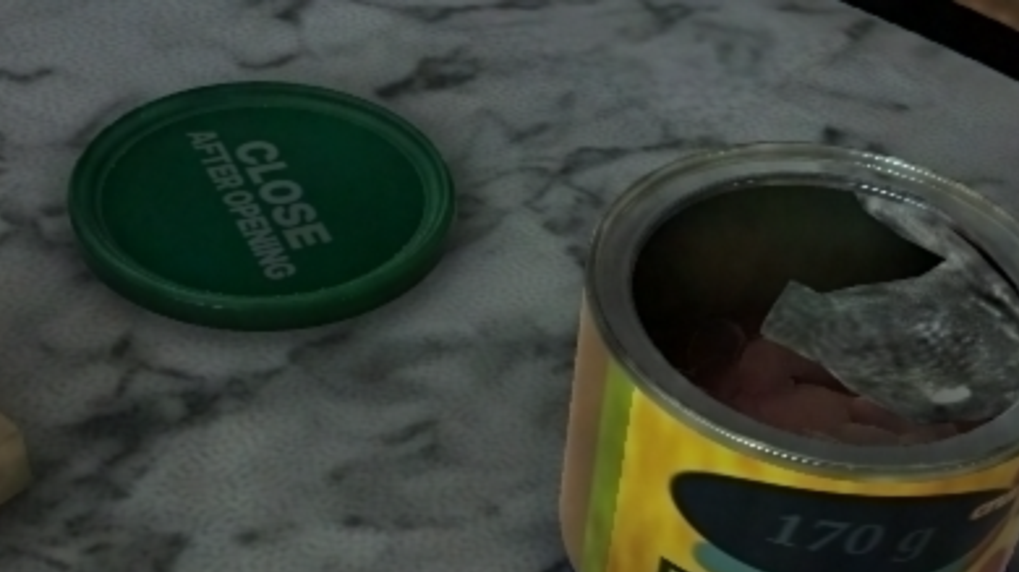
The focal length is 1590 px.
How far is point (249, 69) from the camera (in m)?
0.41
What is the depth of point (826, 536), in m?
0.25
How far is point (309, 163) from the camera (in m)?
0.38
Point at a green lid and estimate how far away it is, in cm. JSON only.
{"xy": [330, 184], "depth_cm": 37.3}
